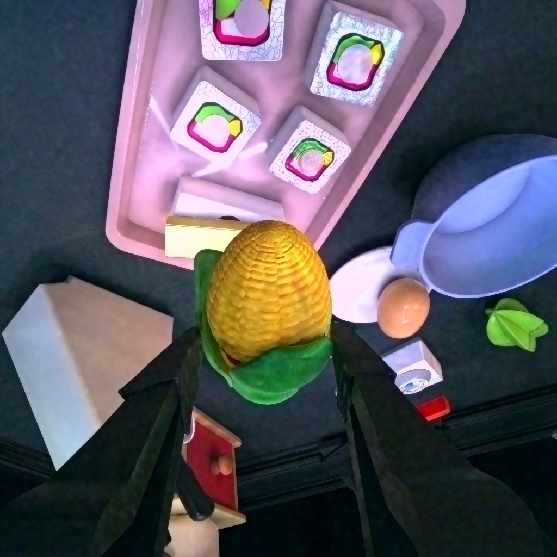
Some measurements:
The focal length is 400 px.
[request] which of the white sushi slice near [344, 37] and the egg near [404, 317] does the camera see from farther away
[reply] the egg
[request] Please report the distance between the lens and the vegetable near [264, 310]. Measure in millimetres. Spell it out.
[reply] one hundred three millimetres
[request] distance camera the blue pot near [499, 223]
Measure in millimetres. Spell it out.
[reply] three hundred thirteen millimetres
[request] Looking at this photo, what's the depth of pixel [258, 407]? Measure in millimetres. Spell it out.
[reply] five hundred eight millimetres
